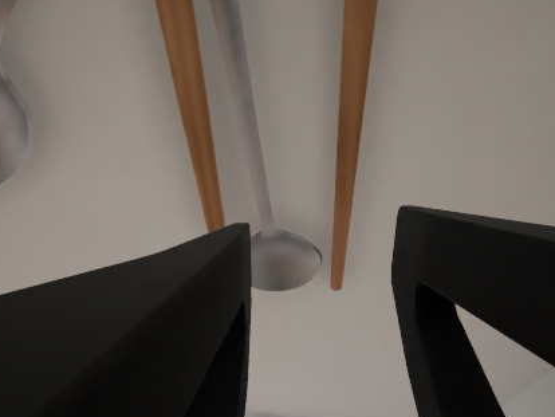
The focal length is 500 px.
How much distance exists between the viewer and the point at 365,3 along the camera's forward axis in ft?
0.362

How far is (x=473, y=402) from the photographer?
0.063 meters

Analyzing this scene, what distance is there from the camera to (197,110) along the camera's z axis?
125mm

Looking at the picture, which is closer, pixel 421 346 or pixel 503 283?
pixel 503 283

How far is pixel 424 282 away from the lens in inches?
2.65

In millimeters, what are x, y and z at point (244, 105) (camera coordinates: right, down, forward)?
(-8, -25, 124)

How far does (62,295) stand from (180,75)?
0.301 ft

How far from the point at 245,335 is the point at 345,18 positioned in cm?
7.7

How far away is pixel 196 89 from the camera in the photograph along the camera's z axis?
0.121 metres

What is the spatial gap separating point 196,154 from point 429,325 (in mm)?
85

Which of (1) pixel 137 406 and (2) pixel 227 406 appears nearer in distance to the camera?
(1) pixel 137 406

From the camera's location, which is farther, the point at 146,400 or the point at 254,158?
the point at 254,158

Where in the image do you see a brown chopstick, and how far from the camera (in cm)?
(182, 23), 10.8 cm

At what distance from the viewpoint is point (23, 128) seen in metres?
0.134

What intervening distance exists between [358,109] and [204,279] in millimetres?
98

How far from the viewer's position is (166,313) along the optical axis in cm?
3.1

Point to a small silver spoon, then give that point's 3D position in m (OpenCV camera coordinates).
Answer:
[283, 267], at (0.002, 0.022, 0.186)

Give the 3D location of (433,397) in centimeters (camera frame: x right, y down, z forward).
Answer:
(2.0, 2.4, 6.5)

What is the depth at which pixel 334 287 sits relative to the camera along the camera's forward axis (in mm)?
189
